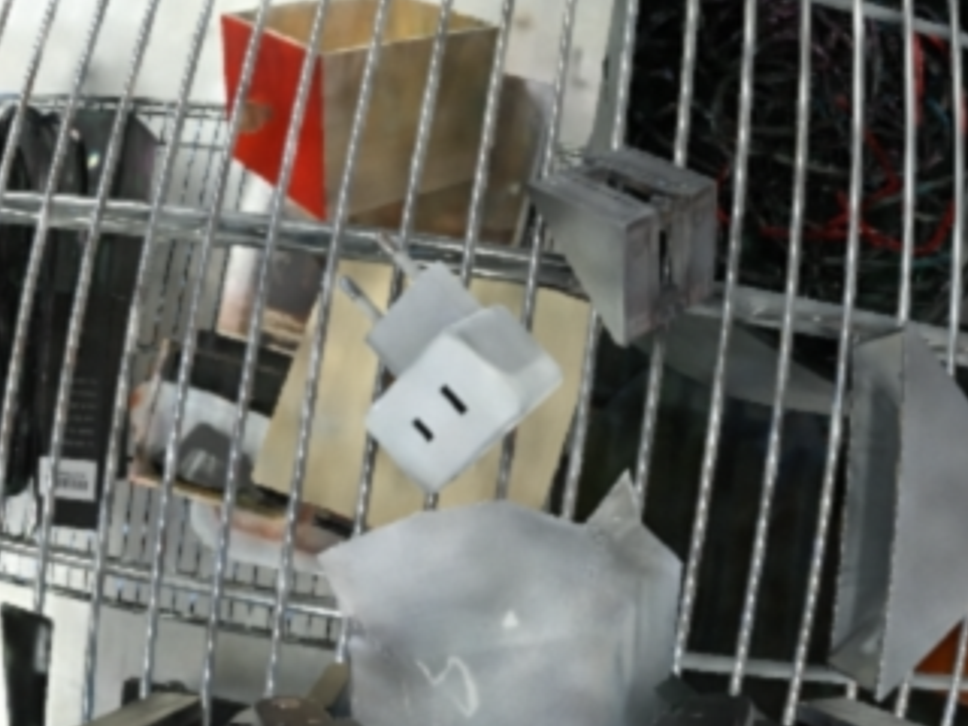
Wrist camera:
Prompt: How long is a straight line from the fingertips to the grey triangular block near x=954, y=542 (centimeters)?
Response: 13.5 centimeters

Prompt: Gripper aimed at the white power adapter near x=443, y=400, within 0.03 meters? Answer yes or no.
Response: no

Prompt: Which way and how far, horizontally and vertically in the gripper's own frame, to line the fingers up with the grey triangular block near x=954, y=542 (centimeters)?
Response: right 12.8 centimeters / up 3.1 centimeters

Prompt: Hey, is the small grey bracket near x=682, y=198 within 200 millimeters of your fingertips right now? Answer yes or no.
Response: yes

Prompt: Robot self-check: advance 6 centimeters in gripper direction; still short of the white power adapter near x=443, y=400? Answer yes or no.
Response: no

